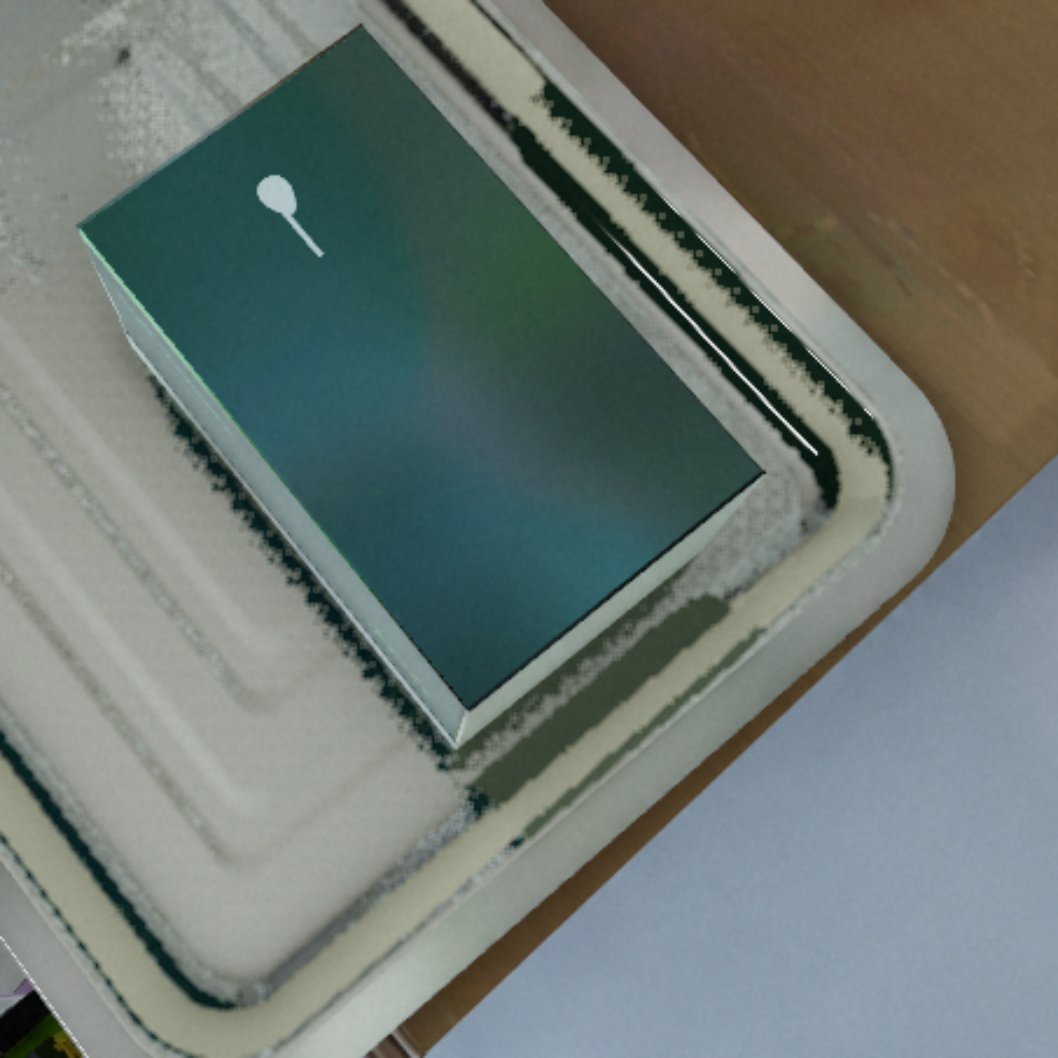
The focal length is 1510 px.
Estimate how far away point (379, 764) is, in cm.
39.2
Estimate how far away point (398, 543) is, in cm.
32.8
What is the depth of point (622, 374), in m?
0.337
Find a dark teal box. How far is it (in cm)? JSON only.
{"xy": [400, 337], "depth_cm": 34.0}
